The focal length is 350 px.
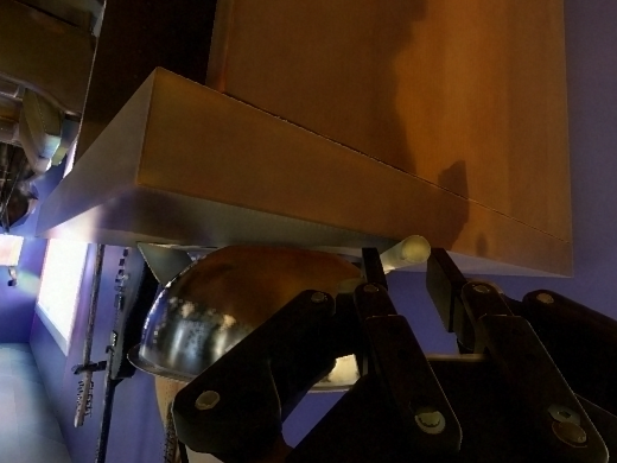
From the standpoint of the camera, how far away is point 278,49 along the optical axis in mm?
121

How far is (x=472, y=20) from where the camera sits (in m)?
0.221

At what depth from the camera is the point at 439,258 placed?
148 millimetres

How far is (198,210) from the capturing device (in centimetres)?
12.5

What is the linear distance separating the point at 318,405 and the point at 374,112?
1.931 ft

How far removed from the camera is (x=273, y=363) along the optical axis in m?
0.095

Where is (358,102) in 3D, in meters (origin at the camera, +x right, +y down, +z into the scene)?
(0.023, -0.055, 0.146)

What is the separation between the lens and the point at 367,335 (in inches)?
3.83

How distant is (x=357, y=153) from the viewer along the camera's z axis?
0.145 m

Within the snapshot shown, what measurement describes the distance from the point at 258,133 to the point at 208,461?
0.089 m

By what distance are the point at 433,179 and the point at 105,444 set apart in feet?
4.177

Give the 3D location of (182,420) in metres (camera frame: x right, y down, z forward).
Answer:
(-0.025, 0.039, 0.077)

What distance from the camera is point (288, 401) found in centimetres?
10.5

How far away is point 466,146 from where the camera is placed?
20.7 cm

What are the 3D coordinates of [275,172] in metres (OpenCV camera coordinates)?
(-0.010, -0.020, 0.119)

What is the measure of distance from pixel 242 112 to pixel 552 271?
0.308 meters
